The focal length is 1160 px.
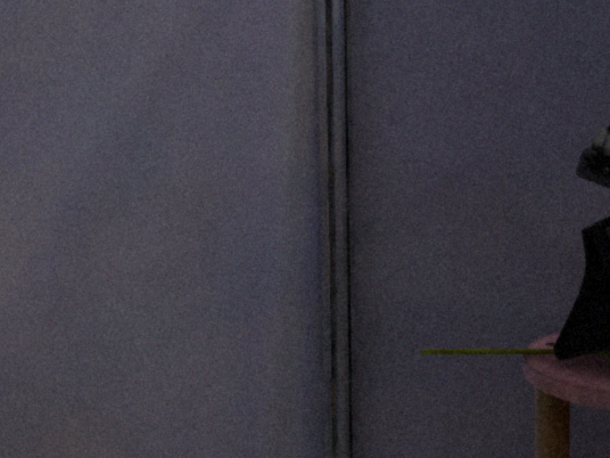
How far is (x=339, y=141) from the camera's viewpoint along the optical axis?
1.291 m

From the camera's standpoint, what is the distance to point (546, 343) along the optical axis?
104.6cm

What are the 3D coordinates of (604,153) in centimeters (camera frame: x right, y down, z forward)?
(23.8, -6.0, 93.1)

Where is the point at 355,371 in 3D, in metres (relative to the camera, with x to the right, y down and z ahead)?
(0.059, 0.167, 1.366)

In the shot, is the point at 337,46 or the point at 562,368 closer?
the point at 562,368

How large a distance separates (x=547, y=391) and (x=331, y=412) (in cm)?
43.8

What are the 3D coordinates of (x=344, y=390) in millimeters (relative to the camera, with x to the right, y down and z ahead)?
(45, 186, 1347)

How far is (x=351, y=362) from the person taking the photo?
135.8 centimetres

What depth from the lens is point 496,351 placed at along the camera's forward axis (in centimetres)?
102.9

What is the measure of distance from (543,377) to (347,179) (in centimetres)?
42.1

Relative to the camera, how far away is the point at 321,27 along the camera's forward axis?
4.189 ft

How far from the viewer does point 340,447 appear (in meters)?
1.363

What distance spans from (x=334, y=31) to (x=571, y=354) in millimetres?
475

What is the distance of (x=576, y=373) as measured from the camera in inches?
38.15

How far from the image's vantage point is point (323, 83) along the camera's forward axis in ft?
4.226

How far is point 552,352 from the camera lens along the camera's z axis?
1004mm

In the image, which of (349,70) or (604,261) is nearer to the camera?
(604,261)

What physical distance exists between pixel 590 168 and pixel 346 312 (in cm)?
45.7

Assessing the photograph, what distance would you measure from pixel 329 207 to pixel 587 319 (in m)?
0.421

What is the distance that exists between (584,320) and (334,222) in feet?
1.363

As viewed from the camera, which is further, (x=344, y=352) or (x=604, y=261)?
(x=344, y=352)
